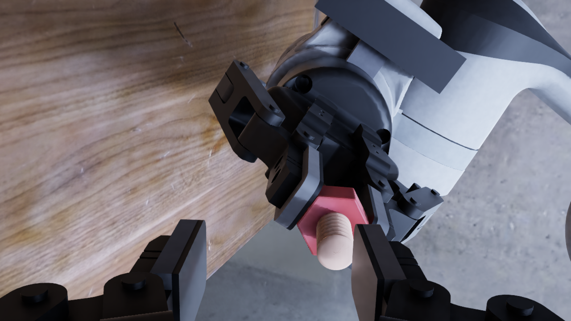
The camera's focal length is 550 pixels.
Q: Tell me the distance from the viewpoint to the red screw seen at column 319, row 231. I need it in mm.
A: 180 millimetres
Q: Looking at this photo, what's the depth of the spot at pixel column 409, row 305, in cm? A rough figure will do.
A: 11 centimetres
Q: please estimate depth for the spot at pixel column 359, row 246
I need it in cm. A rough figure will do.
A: 15 centimetres
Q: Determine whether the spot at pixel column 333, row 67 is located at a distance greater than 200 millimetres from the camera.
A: yes
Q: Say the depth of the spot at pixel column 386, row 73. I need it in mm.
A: 351 millimetres
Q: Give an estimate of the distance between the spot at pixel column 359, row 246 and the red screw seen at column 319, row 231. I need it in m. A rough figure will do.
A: 0.03 metres
